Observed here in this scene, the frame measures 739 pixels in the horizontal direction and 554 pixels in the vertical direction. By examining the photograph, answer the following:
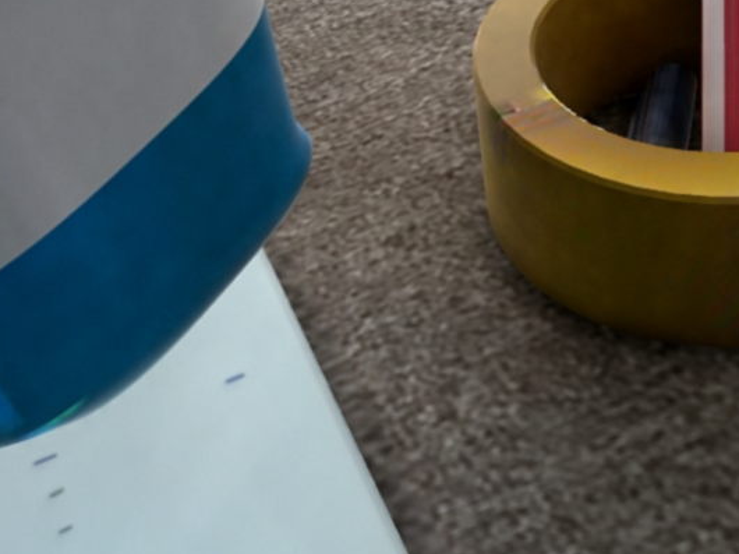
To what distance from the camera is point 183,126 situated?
0.415ft

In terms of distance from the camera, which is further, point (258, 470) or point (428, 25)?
point (428, 25)

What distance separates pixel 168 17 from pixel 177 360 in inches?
4.39

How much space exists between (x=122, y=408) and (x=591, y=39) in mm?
151

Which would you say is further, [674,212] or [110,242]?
[674,212]

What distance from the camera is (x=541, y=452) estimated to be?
0.618 ft

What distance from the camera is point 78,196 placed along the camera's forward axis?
114mm

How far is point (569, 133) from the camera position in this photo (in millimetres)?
184

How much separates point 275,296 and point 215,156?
9.1 centimetres

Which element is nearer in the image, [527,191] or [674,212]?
[674,212]

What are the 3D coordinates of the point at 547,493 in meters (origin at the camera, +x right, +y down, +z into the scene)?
(0.035, 0.043, 0.182)

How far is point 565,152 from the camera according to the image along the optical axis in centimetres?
18.0

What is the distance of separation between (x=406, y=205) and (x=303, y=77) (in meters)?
0.073

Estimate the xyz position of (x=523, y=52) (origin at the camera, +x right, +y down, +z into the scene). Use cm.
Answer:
(3.5, -5.1, 20.4)

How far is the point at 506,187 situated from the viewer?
0.665 feet

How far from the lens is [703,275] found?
7.12 inches

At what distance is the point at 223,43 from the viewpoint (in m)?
0.130
